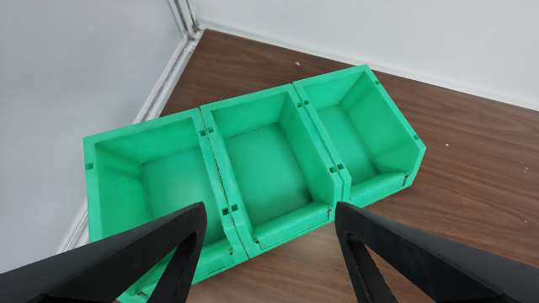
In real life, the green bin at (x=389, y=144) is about 18.4 cm long.
